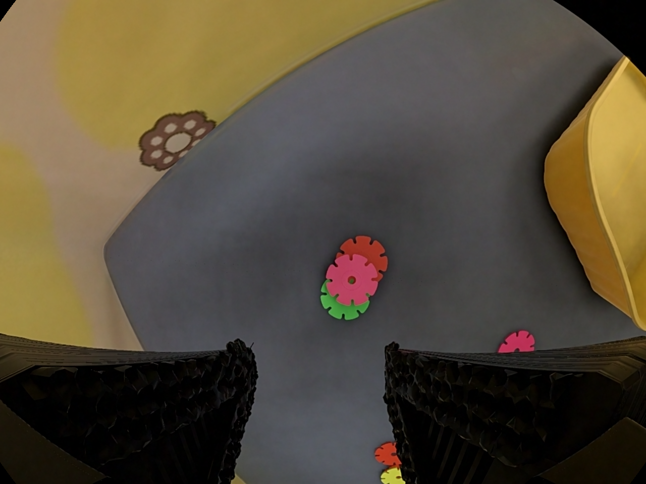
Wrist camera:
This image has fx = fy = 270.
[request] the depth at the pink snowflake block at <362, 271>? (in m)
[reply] 0.168m
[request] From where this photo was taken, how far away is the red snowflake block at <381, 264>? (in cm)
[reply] 16.9cm
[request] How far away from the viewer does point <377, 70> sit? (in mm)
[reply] 163mm
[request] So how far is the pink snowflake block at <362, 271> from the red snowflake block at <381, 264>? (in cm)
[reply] 1.3cm
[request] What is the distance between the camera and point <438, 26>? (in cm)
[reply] 14.9cm
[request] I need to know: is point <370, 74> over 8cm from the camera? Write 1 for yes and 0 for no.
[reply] 1
